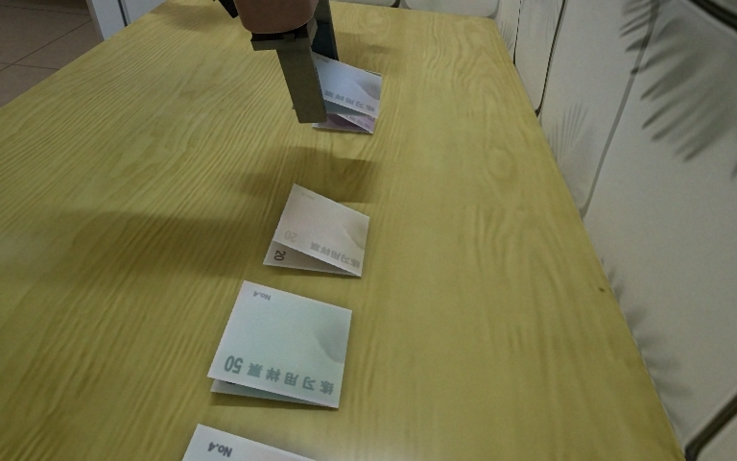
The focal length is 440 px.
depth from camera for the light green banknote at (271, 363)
About 9.8 inches
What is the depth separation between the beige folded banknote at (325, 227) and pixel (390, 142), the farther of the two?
About 5.1 inches
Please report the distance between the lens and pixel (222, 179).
About 15.5 inches
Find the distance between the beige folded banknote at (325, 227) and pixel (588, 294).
About 8.0 inches
